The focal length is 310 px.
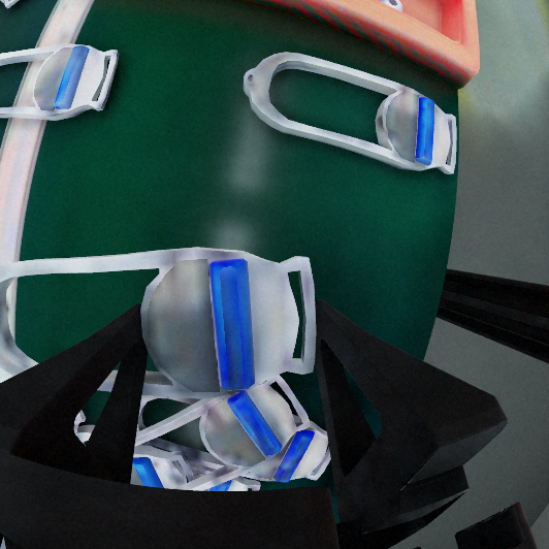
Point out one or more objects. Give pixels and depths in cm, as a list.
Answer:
- buckle [232,439]: 17.3 cm

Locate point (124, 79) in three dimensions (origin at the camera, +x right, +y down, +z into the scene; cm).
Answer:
(-9.6, -12.7, 16.0)

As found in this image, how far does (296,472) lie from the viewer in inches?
7.87

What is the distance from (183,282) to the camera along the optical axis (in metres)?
0.104

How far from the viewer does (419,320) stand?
20.8cm

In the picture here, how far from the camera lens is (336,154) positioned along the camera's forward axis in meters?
0.185

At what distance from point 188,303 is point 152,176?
4.16 inches

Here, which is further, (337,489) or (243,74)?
(243,74)

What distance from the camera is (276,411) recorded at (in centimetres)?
18.1

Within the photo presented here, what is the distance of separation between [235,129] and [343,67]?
83 mm

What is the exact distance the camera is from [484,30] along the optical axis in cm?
100.1

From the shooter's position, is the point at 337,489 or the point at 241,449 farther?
the point at 241,449

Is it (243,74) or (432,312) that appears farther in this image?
(432,312)

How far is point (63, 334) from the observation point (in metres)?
0.177

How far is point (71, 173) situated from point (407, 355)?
0.671 feet

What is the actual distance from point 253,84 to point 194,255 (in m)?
0.122

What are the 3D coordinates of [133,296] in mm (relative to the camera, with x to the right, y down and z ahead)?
(-86, 15, 180)

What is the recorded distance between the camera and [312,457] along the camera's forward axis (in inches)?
7.86
